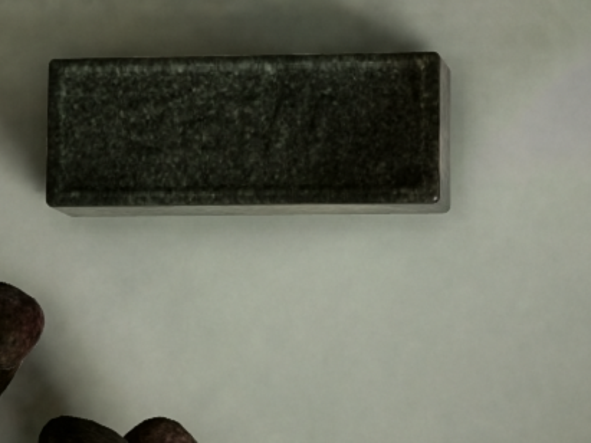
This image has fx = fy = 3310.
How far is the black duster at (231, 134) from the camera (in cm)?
104.6
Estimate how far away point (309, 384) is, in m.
1.05
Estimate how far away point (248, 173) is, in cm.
103.4
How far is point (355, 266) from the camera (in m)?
1.06
